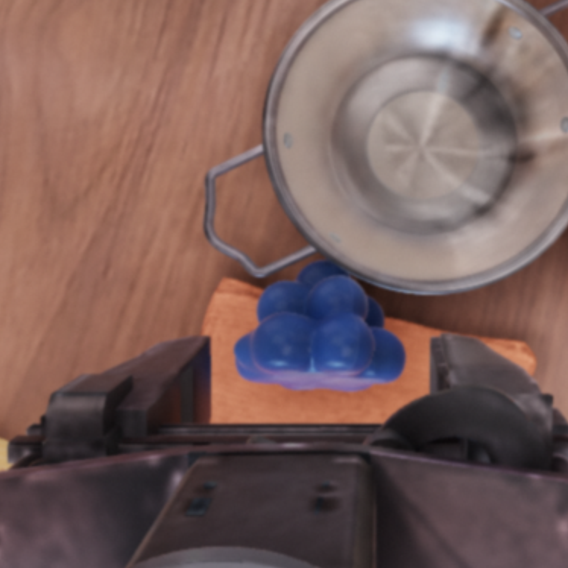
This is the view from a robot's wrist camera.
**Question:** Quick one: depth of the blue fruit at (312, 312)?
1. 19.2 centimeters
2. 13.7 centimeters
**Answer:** 1

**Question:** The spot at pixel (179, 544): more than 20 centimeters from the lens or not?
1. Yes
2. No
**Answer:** 2

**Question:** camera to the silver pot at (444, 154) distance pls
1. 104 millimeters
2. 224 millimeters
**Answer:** 2

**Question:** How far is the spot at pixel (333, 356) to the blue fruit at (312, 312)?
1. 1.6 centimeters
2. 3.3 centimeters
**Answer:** 1

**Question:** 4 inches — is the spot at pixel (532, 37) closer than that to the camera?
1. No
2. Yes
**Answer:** 1

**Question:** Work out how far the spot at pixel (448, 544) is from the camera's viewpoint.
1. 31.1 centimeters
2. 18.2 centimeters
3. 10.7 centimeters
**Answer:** 3

